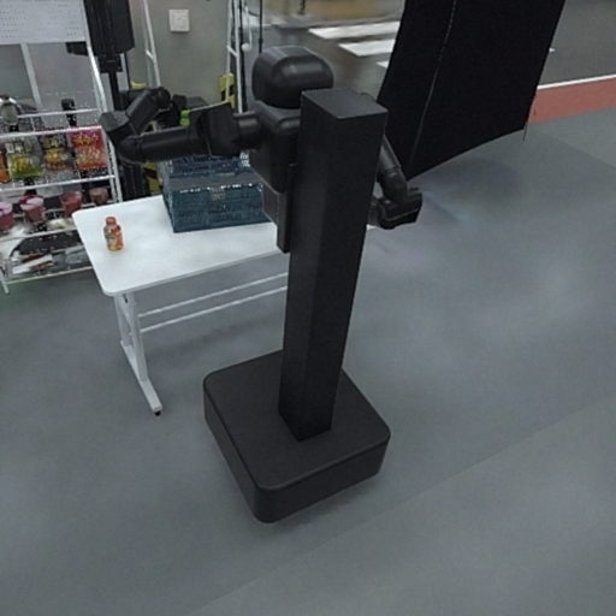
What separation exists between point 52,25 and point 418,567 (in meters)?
2.868

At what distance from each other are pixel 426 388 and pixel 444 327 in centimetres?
49.2

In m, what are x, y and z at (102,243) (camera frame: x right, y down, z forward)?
(-0.802, -0.252, 2.117)

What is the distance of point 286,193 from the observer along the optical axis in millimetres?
1512

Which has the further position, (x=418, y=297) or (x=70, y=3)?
(x=418, y=297)

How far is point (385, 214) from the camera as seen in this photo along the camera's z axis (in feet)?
5.309

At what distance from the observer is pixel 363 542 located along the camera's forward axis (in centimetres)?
205.6

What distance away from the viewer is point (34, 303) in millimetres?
2993

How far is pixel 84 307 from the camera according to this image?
299.4 cm

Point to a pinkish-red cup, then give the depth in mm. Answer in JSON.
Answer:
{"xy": [33, 212], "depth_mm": 2925}

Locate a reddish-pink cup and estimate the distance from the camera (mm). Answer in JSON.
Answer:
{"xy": [70, 208], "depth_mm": 2996}

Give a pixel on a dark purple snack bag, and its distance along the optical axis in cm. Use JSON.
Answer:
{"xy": [55, 147], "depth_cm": 283.7}

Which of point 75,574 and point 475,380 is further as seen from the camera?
point 475,380

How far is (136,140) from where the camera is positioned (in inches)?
59.08

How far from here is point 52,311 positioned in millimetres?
2956

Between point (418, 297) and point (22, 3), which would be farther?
point (418, 297)

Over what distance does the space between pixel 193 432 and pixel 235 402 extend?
0.384m

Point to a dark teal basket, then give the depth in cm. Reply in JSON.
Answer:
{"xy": [235, 214], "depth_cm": 226.7}

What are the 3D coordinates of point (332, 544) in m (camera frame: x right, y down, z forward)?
(0.093, 0.891, 2.041)

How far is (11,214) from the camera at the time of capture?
2.880 metres

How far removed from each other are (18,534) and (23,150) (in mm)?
1861
